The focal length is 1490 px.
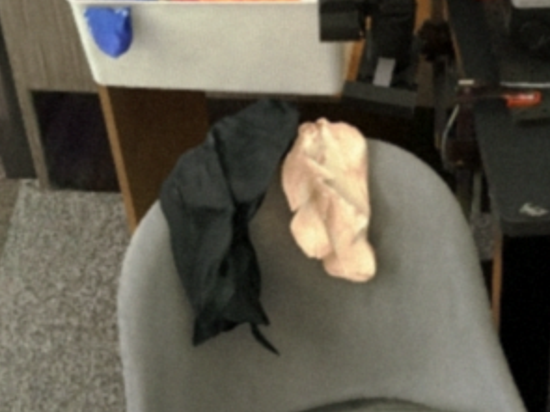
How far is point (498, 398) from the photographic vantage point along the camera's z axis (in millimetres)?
1842

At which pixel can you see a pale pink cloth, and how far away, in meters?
[336, 196], 1.711 meters

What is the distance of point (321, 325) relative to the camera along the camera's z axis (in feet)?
6.027

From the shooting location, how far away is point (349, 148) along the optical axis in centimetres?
171.7

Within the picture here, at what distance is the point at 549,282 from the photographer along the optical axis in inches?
84.18

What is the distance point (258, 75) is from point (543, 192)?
482 millimetres

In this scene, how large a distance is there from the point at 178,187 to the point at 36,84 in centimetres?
110.3

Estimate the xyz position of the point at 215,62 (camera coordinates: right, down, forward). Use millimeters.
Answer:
(-81, -195, 2013)

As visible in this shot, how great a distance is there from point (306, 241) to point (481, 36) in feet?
1.309

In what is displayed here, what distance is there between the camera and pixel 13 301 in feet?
8.915

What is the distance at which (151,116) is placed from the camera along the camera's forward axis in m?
2.326

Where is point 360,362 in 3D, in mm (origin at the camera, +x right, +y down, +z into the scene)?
(107, 196, 1871)

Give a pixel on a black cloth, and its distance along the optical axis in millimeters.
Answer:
(191, 204), 1685 millimeters

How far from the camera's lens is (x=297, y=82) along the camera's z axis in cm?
201.6

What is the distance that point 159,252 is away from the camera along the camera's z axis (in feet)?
5.552
